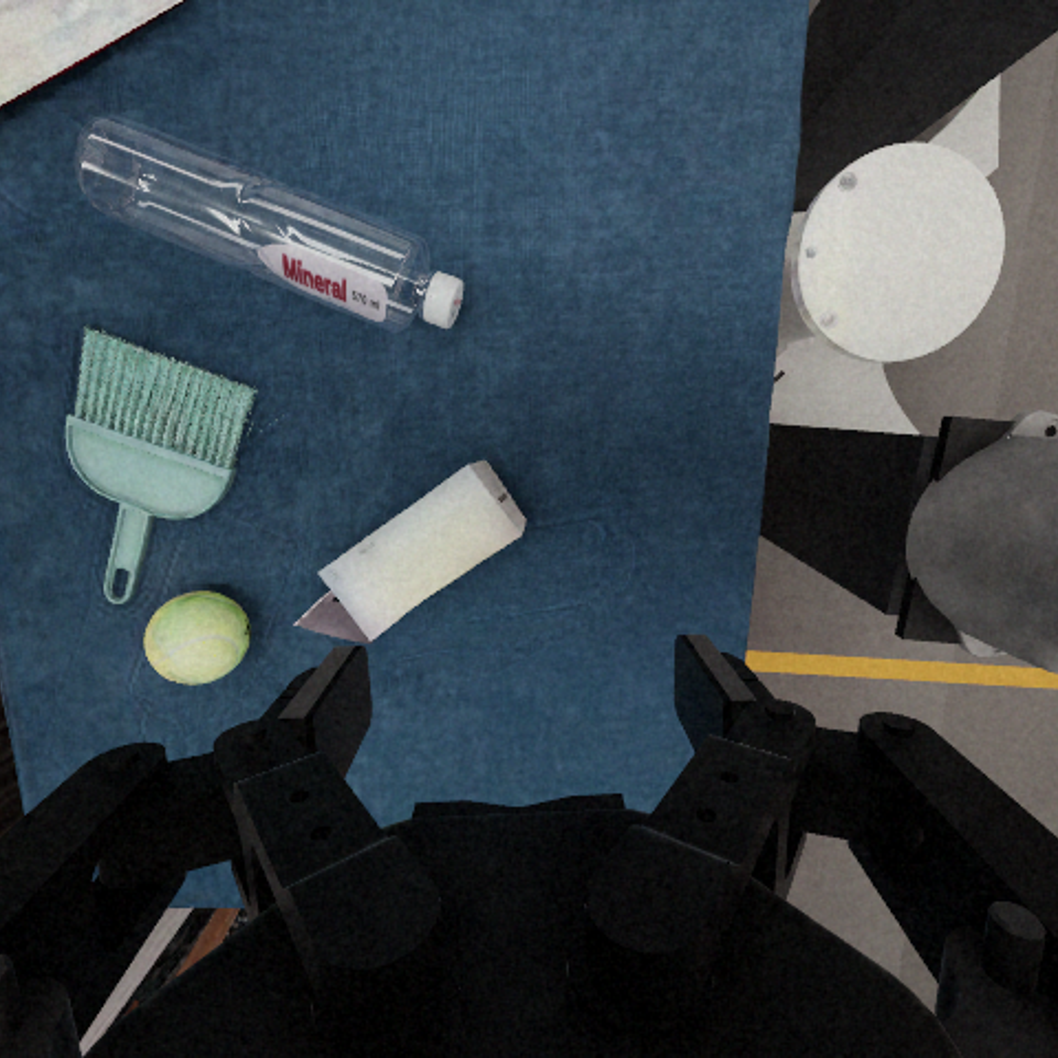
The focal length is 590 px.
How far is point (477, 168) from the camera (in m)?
0.398
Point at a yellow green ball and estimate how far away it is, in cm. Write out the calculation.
Location: (203, 631)
Opposite edges: (163, 604), (231, 672)
Size in the image = √((231 − 163)² + (672 − 604)²) = 96 px
Physical size ≈ 6.6 cm
Depth = focal length × physical size / size in the image = 590 × 6.6 / 96 = 40.6 cm
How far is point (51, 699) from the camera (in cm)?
47.7
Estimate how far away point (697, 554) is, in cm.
45.0
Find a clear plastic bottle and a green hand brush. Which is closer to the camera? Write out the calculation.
Clear plastic bottle: at (347, 263), depth ≈ 35.2 cm
Green hand brush: at (153, 481), depth ≈ 43.6 cm
Compare the depths: 35.2 < 43.6
Closer: clear plastic bottle
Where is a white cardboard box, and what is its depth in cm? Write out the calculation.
Location: (468, 512)
Opposite edges: (312, 630), (506, 491)
Size in the image = √((506 − 312)² + (630 − 491)²) = 239 px
Physical size ≈ 16.6 cm
Depth = focal length × physical size / size in the image = 590 × 16.6 / 239 = 41.0 cm
